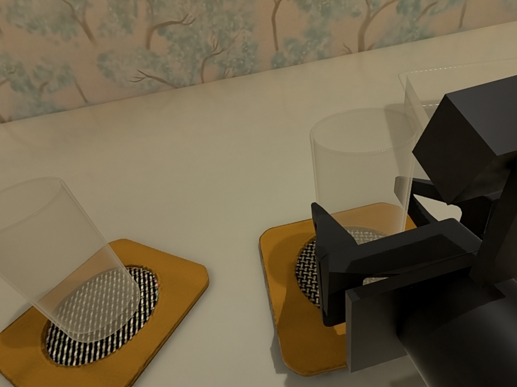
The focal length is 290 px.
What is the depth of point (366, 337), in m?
0.135
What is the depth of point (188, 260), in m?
0.282
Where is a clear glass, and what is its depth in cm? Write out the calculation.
Pixel: (85, 276)
Endpoints: (0, 190), (105, 337)
Span in the image = √((105 - 0)² + (337 - 190)²) = 181 px
Real span ≈ 12.9 cm
Depth = focal length × real span / span in the image = 290 × 12.9 / 181 = 20.7 cm
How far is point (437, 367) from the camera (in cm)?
11.2
